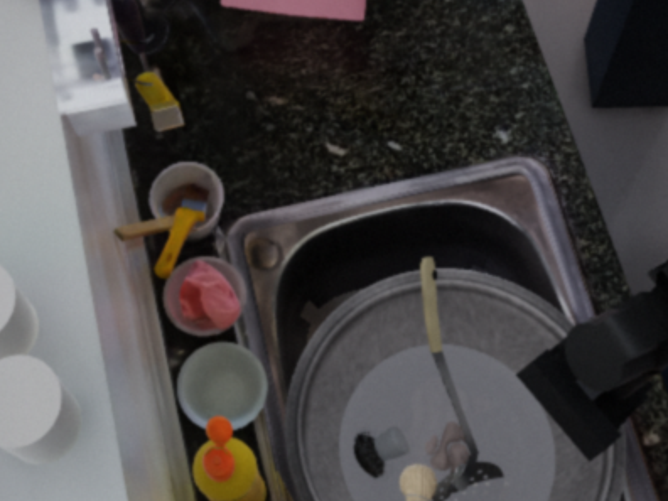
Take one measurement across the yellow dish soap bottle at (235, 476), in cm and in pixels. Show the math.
True size ≈ 5.3 cm
Edge pixels: (204, 492), (256, 466)
Size in the image = √((256 - 204)² + (492 - 466)²) = 58 px
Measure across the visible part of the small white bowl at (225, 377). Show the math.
True size ≈ 9.8 cm
Edge pixels: (177, 386), (267, 386)
Size in the image = 267 - 177 = 90 px
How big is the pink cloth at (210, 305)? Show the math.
True size ≈ 6.9 cm
Edge pixels: (210, 265), (210, 328)
Size in the image = 328 - 265 = 63 px
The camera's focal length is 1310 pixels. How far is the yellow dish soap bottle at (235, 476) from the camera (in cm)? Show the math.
Distance from the camera = focal length · true size / size in the image = 1310 · 5.3 / 58 = 119.7 cm
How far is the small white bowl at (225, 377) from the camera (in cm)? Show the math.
Distance from the camera = focal length · true size / size in the image = 1310 · 9.8 / 90 = 142.6 cm
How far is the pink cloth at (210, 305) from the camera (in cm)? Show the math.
Distance from the camera = focal length · true size / size in the image = 1310 · 6.9 / 63 = 143.5 cm
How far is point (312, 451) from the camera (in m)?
1.424
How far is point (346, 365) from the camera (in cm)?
149.1
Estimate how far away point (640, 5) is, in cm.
200.1
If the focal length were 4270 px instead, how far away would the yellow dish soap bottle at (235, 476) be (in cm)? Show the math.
Distance from the camera = focal length · true size / size in the image = 4270 · 5.3 / 58 = 390.2 cm
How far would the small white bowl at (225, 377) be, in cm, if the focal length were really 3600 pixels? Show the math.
Distance from the camera = focal length · true size / size in the image = 3600 · 9.8 / 90 = 392.0 cm
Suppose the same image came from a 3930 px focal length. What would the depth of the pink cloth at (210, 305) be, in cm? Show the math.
Distance from the camera = focal length · true size / size in the image = 3930 · 6.9 / 63 = 430.4 cm
